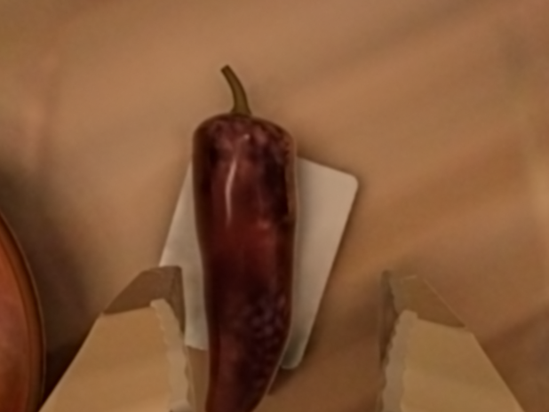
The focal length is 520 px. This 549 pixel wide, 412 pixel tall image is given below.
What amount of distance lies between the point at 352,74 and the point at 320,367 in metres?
0.14

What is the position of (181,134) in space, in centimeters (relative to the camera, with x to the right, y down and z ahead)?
(-4.4, -3.4, 24.4)

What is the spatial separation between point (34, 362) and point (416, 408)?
152mm

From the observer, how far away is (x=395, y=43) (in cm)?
25.2

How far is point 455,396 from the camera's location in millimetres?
95

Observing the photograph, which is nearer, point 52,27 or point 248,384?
point 248,384

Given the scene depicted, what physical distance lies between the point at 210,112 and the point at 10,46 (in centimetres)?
9.6

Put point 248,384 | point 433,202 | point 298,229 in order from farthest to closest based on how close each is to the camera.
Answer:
point 433,202 > point 298,229 > point 248,384

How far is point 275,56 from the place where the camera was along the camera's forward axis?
0.813 feet

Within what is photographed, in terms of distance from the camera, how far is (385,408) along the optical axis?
0.302 ft

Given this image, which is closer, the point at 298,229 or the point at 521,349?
the point at 298,229

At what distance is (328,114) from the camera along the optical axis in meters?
0.25

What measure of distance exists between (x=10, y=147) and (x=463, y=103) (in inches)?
8.52

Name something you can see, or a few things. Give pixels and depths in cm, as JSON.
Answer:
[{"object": "dark red pepper", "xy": [236, 162], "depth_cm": 19.3}]

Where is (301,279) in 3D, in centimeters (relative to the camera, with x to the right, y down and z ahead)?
(1.2, 3.3, 23.3)

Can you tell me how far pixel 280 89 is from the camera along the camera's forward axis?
0.813ft

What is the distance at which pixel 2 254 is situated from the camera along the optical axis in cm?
21.5

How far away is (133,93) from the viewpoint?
243 mm
